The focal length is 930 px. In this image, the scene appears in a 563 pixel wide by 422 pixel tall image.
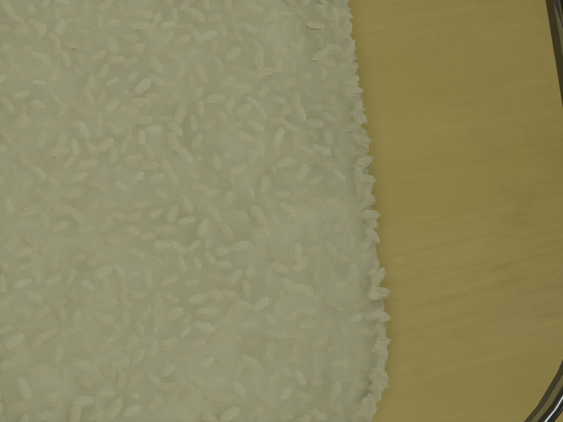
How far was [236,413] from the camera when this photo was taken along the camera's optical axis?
20.5 cm

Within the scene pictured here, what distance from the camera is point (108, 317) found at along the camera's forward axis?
209mm

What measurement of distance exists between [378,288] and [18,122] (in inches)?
3.73

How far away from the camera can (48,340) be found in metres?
0.206

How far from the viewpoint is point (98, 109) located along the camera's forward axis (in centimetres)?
22.8

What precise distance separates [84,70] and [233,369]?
0.083 m

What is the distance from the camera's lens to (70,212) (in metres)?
0.218

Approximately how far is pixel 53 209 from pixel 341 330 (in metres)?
0.073

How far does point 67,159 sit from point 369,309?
0.263 ft

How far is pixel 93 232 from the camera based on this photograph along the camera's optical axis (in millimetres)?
218

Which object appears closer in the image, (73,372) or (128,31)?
(73,372)

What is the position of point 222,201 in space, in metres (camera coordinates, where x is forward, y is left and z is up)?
(0.222, 0.014, 0.002)

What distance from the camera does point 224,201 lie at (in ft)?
0.728

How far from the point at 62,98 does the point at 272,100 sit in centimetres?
5.2

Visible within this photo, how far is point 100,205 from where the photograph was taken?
22.0 cm

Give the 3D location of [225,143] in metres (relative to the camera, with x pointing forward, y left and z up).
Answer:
(0.226, 0.014, 0.017)

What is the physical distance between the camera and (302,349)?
21.3cm

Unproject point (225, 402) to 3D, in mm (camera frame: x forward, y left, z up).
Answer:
(207, 12, -43)
